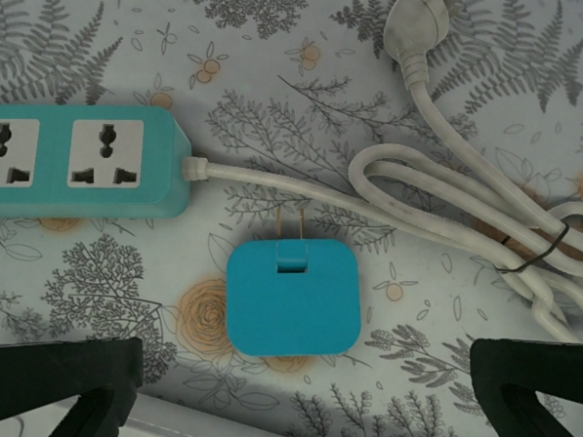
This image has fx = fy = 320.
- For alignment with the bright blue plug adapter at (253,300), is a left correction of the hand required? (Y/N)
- Y.
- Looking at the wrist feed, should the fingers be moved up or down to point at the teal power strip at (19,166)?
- Up.
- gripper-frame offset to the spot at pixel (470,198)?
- 7.9 cm right, 4.6 cm up, 6.0 cm forward.
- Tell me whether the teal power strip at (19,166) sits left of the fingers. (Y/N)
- Y.
